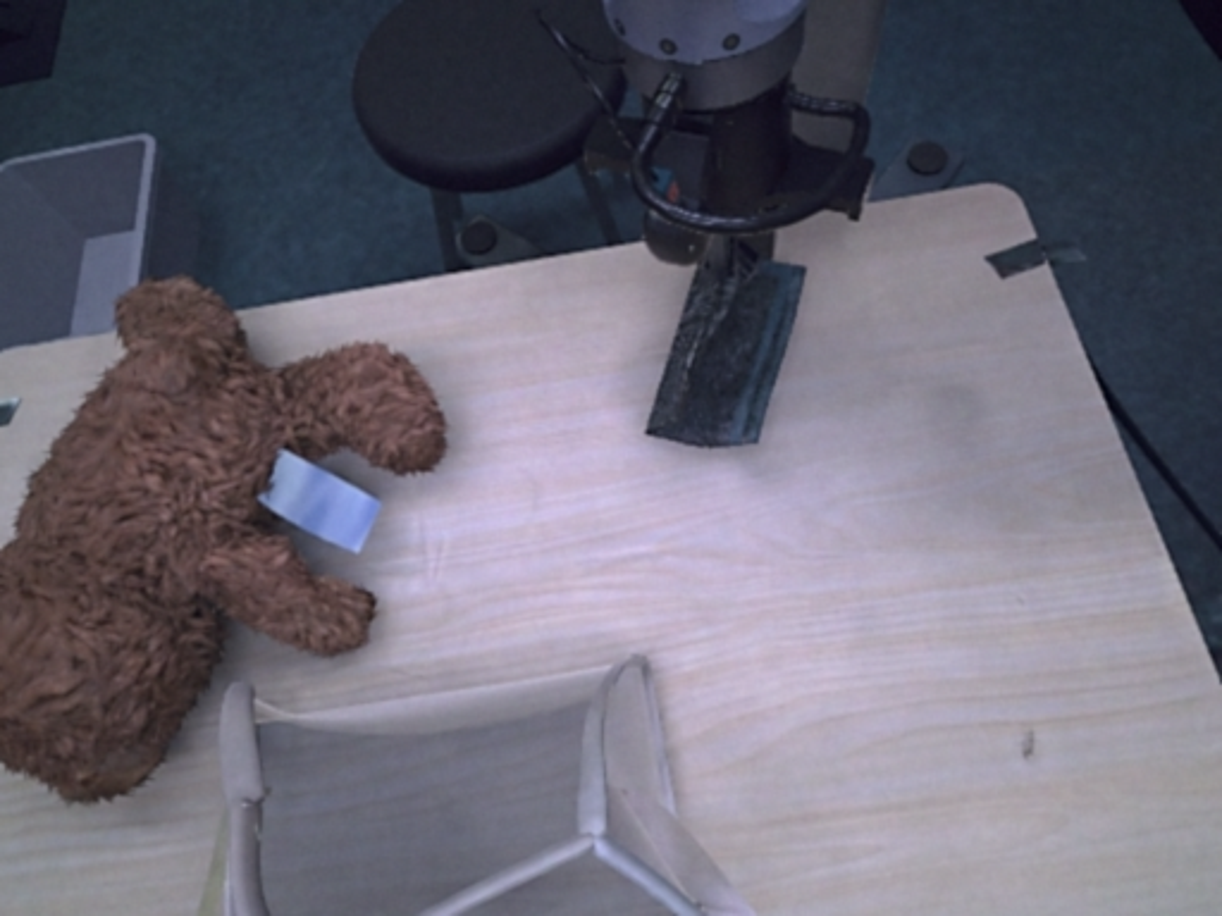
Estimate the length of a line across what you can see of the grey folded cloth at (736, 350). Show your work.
Real size: about 7.6 cm
Edge pixels: (675, 331), (782, 364)
Size in pixels = sqrt((782 - 675)^2 + (364 - 331)^2) = 112 px
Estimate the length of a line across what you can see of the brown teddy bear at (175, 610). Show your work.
Real size: about 26.3 cm
Edge pixels: (95, 805), (277, 367)
Size in pixels = sqrt((277 - 95)^2 + (805 - 367)^2) = 474 px
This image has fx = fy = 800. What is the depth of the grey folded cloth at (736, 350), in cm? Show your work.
Distance = focal length * real size / size in pixels = 800 * 7.6 / 112 = 54.3 cm
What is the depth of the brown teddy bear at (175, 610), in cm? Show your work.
Distance = focal length * real size / size in pixels = 800 * 26.3 / 474 = 44.4 cm
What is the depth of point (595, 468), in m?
0.53
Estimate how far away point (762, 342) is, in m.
0.55
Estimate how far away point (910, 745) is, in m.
0.45
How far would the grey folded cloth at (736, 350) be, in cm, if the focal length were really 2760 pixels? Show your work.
Distance = focal length * real size / size in pixels = 2760 * 7.6 / 112 = 187.3 cm
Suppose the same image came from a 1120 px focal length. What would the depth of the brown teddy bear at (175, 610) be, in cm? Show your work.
Distance = focal length * real size / size in pixels = 1120 * 26.3 / 474 = 62.1 cm
